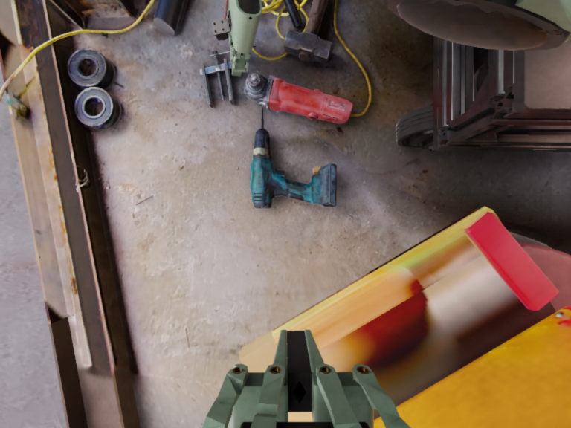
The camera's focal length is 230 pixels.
Q: Estimate the camera's range to the red angle grinder at (286, 93). Round it.
A: 0.53 meters.
Q: Taking depth into account, what's the distance between point (527, 143) and the hammer at (308, 47)? Round it.
A: 0.47 meters.
Q: Give me the range from the camera to the thick metal bar at (160, 20). Round it.
A: 0.55 meters.
Q: what is distance of the teal cordless drill at (271, 183) to the camera
Round it.
A: 0.54 meters.
Q: Could you check which is nearer to the camera, the steel bearing ring at (108, 109) or point (563, 265)?
A: Point (563, 265).
Q: Looking at this photo, what's the depth of the steel gear puller at (218, 71)? Round it.
A: 0.58 meters.
